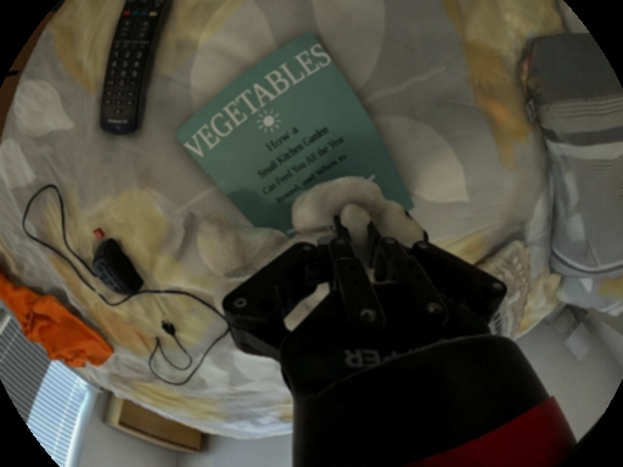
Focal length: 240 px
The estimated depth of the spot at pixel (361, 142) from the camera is 21.5 cm.
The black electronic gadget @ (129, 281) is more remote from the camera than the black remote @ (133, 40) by 15.9 cm.
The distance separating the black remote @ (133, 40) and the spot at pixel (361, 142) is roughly 26.7 cm.
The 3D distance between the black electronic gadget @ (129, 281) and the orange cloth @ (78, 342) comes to 33.3 cm.
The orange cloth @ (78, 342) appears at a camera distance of 32.6 cm.
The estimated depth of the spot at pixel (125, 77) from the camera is 15.4 cm.
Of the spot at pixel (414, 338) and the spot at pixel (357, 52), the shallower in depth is the spot at pixel (414, 338).
